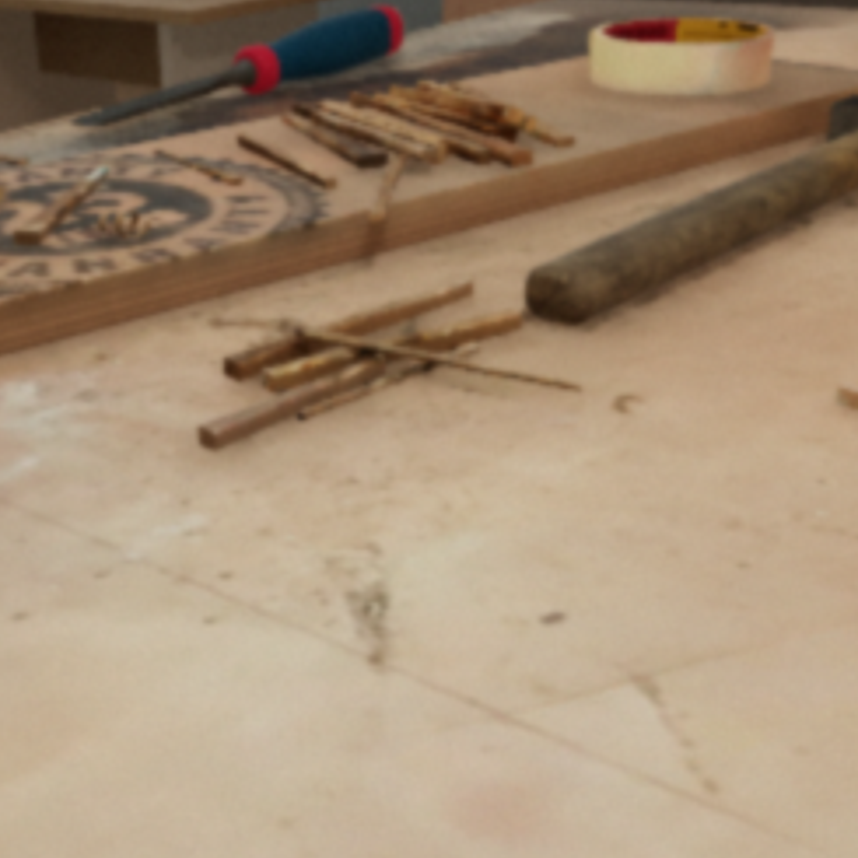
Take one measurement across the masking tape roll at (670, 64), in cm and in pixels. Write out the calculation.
Actual span ≈ 8.5 cm
Edges: (588, 56), (769, 56)
Span in pixels = 769 - 588 = 181 px
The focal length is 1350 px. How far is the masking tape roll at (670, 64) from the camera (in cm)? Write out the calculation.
Depth = focal length × actual span / span in pixels = 1350 × 8.5 / 181 = 63.4 cm
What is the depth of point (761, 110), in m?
0.613
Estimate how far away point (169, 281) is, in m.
0.456
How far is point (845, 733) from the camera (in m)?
0.245
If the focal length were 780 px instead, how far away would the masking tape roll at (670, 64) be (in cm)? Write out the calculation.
Depth = focal length × actual span / span in pixels = 780 × 8.5 / 181 = 36.6 cm
